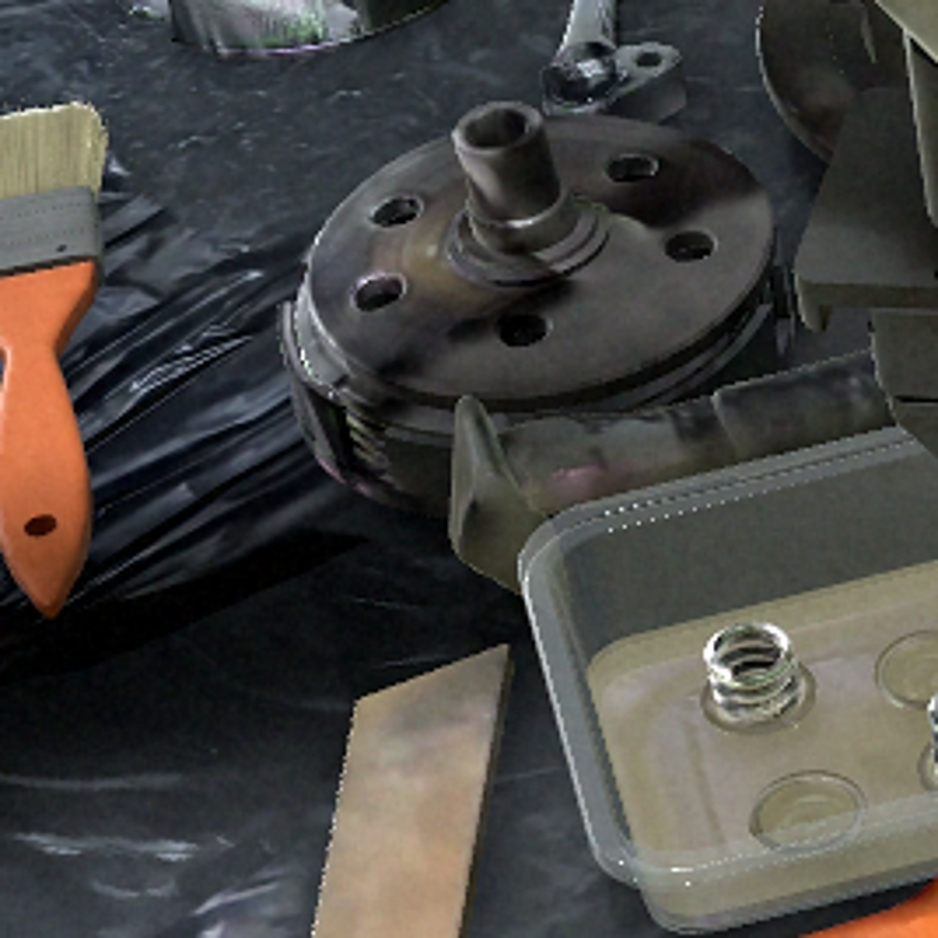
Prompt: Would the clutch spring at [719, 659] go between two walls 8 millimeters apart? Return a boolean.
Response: false

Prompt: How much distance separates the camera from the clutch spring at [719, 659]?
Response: 1011 millimeters

